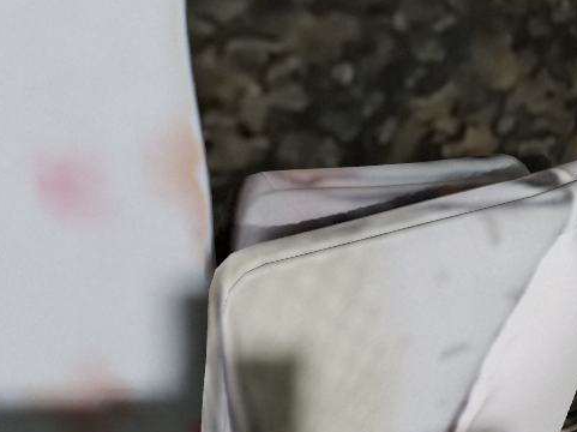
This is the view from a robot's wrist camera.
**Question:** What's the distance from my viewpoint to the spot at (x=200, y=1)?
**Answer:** 12.7 centimetres.

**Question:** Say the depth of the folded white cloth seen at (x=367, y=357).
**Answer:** 11.3 centimetres.

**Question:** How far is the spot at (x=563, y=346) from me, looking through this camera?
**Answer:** 14.2 centimetres.

